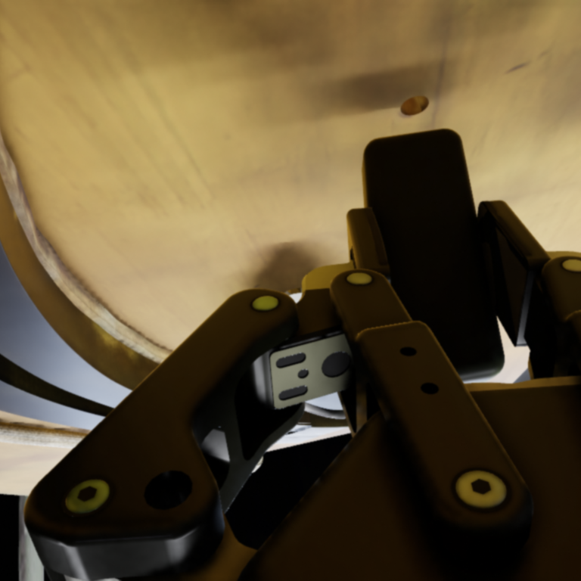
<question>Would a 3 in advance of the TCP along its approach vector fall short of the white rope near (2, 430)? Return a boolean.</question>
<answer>true</answer>
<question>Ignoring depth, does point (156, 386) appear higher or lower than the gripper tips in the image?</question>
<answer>lower</answer>
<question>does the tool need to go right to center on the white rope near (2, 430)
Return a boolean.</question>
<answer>false</answer>
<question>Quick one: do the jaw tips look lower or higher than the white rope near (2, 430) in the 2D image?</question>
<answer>higher</answer>
